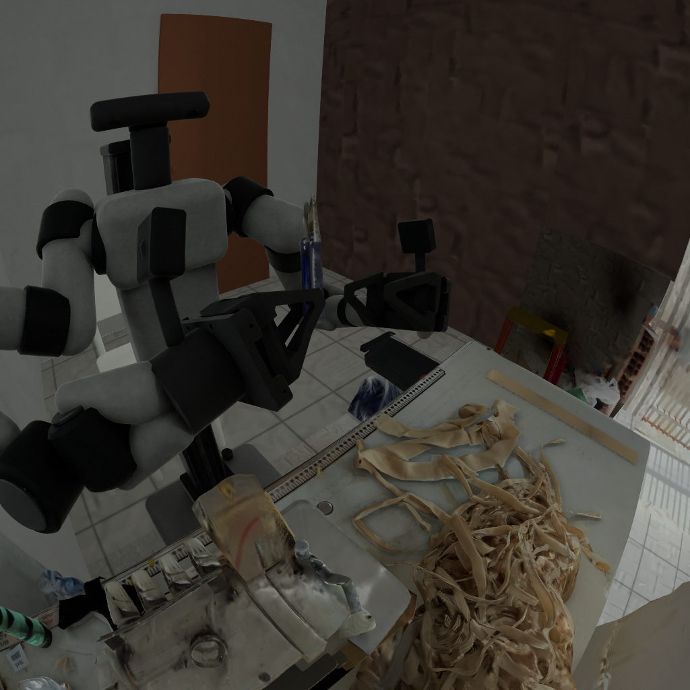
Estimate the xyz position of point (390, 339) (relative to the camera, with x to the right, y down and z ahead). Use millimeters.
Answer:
(124, -14, 962)

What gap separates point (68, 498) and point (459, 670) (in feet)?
1.160

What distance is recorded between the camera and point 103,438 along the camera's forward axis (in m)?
0.172

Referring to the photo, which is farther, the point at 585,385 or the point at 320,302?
the point at 585,385

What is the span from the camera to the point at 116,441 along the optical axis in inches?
7.06

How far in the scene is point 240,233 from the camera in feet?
1.834

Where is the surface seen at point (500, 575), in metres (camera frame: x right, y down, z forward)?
(0.172, 0.255, 0.308)

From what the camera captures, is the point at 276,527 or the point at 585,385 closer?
the point at 276,527

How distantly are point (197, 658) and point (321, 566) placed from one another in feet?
0.397

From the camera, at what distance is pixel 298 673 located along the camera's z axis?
21.8 cm

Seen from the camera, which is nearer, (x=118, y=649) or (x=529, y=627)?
(x=118, y=649)

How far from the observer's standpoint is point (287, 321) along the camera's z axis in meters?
0.286

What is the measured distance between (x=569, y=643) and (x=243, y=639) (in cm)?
31.6

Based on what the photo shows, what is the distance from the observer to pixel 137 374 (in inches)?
7.07

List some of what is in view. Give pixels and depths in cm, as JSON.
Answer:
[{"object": "wide beige fabric strip", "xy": [387, 463], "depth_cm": 55.7}, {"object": "black cloth strip", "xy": [93, 598], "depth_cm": 30.1}, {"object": "thread snips", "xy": [311, 239], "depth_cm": 28.1}, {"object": "black tray", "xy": [380, 356], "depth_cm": 96.6}]

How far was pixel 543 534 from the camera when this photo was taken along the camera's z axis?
1.177ft

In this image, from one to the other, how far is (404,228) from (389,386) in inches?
48.90

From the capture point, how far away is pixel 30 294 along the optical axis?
302mm
